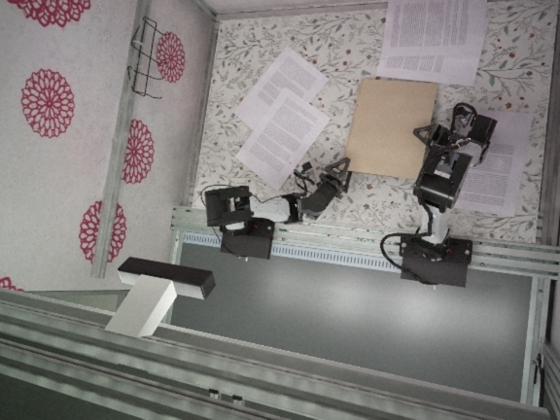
Input: The white printed paper near 294,65 is how far from the surface at 454,100 in meters?
Output: 0.55
Input: What's the camera depth reading for the white printed paper near 294,65 in meters?
Output: 1.82
Input: Along the viewing direction, how far away is the surface at 421,383 in meters?
Output: 0.66
Input: The surface at 441,122 from the surface at 421,383, distance in meters?
Output: 1.10
Input: How far is the surface at 338,58 from the surface at 341,87 in meters?
Output: 0.10
